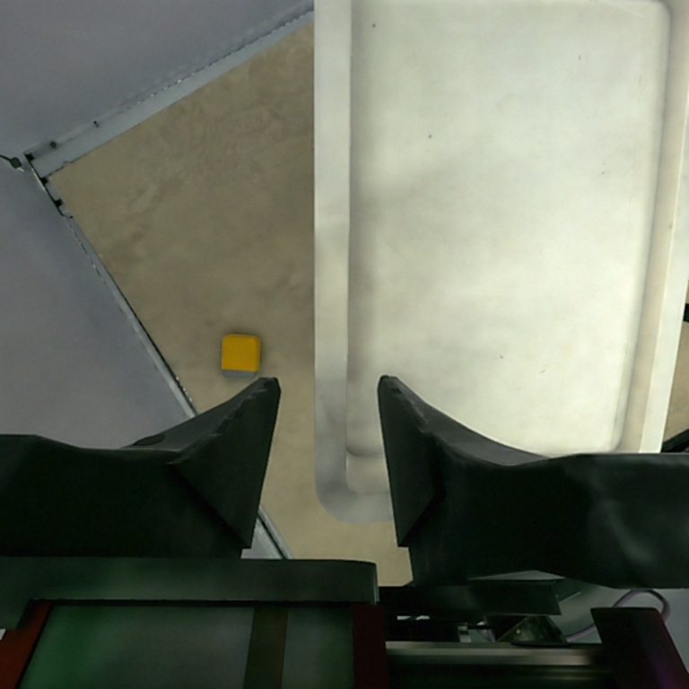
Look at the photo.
What distance separates pixel (296, 503) from the camera?
441 millimeters

From the camera's point of view, how much farther is pixel (68, 213) than pixel (573, 481)?
363 millimeters

Range to pixel (46, 96)?
341 millimeters

Report the depth value at pixel (678, 266).
168 millimeters

Depth check: which is nearer the camera, pixel (72, 148) or pixel (660, 170)?
pixel (660, 170)

Can you estimate how far pixel (46, 96) is from pixel (296, 503)?
555 millimeters

Give me the direct distance from pixel (573, 481) to pixel (68, 213).
550 millimeters

